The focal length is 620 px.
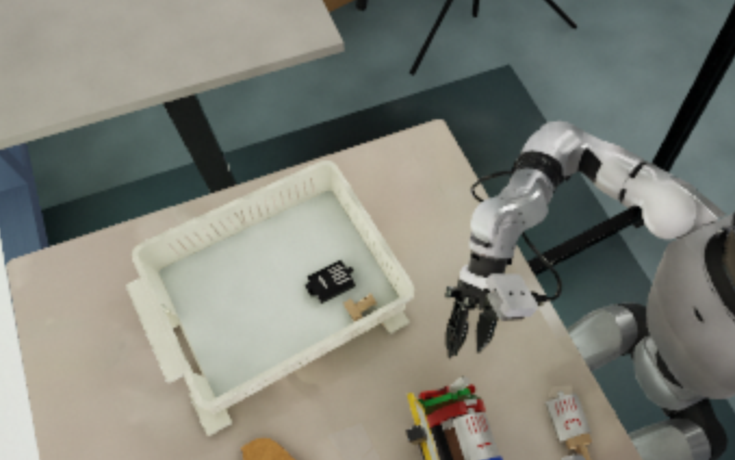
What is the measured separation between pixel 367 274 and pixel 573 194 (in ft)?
4.056

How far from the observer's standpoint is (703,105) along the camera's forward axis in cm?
138.9

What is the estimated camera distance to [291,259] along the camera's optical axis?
1.024 m

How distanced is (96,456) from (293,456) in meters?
0.278

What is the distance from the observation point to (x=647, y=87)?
221.0 centimetres

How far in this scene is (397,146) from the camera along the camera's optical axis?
46.23 inches

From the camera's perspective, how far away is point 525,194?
2.507 ft

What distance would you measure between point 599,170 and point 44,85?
1134 millimetres

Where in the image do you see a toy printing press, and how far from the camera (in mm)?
[434, 409], 814 mm

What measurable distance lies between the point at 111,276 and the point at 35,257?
13.4 centimetres

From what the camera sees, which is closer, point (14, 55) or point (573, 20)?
point (14, 55)

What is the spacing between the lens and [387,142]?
118.1 cm

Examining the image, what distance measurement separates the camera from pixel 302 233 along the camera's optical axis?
1046 millimetres

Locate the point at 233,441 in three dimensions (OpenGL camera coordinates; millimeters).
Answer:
(-191, -309, -935)

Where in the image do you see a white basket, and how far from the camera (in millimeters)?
(256, 285), 1006 millimeters

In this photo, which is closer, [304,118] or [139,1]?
[139,1]

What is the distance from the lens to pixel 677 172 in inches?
79.64

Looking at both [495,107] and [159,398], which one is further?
[495,107]

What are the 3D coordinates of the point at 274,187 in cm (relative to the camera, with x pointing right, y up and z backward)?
(-14.2, 6.6, -101.9)
